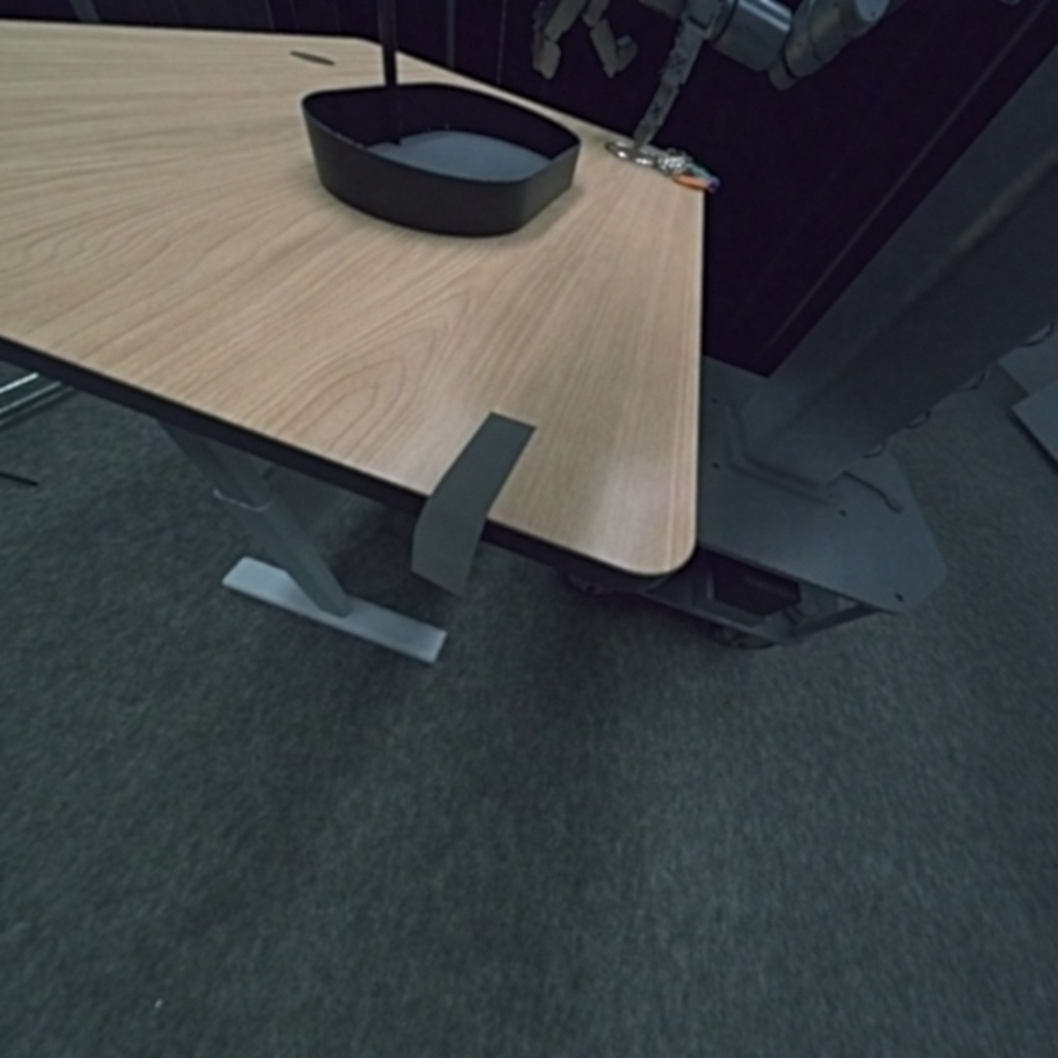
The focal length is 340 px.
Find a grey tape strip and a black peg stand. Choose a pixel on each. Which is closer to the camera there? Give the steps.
Grey tape strip: pixel (434, 547), depth ~ 10.9 cm
Black peg stand: pixel (425, 172), depth ~ 19.8 cm
Comparison: 10.9 < 19.8
Answer: grey tape strip
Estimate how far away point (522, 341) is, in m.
0.18
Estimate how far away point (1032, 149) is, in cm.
29.0
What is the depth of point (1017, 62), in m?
0.82
